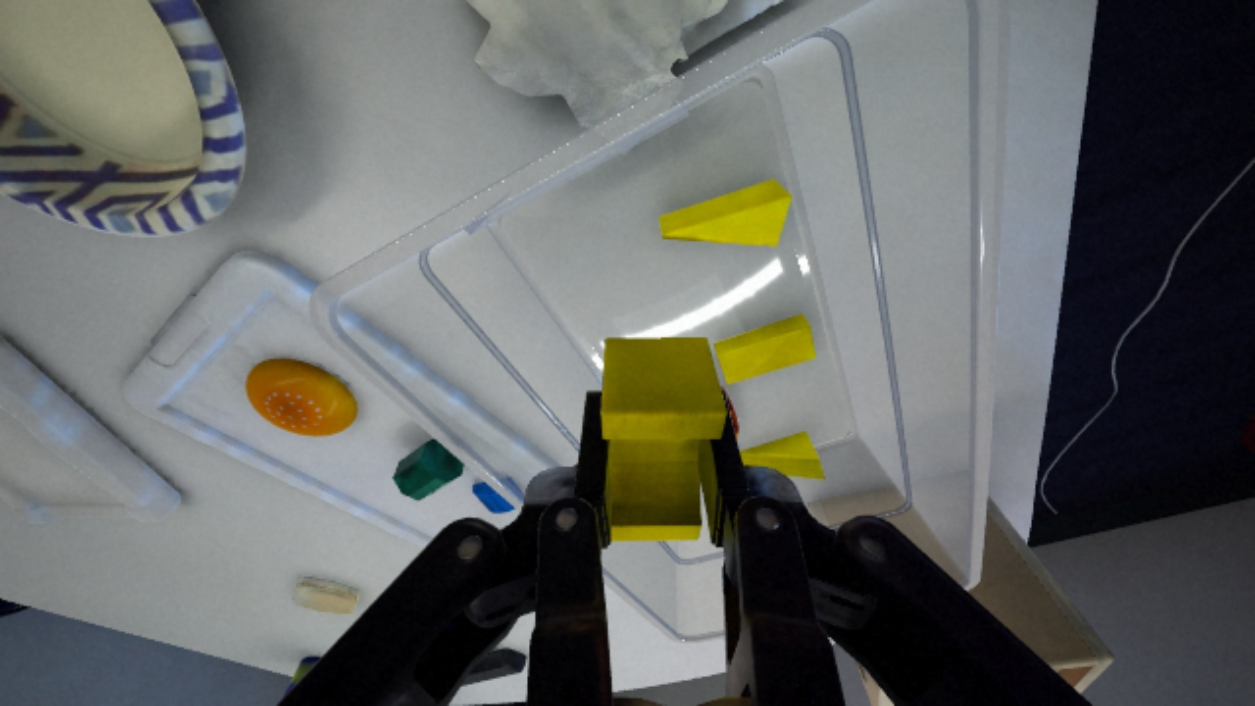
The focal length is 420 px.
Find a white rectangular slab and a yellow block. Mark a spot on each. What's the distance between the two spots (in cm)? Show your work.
White rectangular slab: at (46, 452), depth ≈ 31.8 cm
Yellow block: at (773, 344), depth ≈ 26.4 cm
Offset across the image ≈ 54.2 cm
Depth offset = 31.8 - 26.4 = 5.4 cm
Straight-line distance = √(offset across the image² + depth offset²) = √(54.2² + 5.4²) = 54.5 cm
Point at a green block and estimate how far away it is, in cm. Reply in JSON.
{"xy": [442, 467], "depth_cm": 31.3}
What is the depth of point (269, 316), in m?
0.263
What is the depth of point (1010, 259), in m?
0.250
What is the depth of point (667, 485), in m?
0.129
